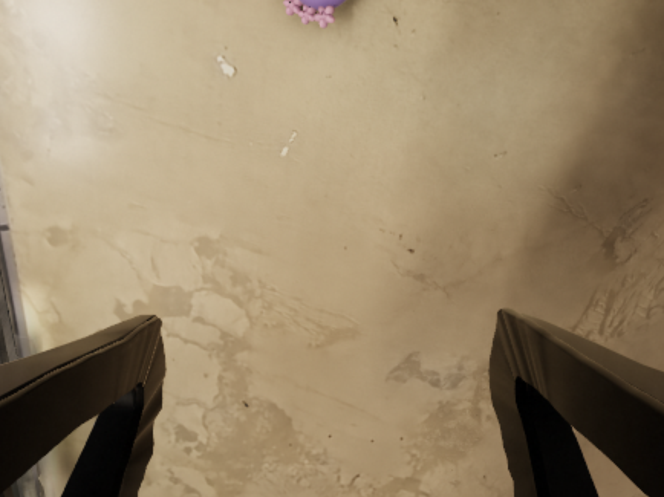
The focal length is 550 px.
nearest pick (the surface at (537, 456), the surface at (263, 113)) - The surface at (537, 456)
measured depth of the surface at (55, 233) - 30.0 centimetres
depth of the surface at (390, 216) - 31.5 centimetres
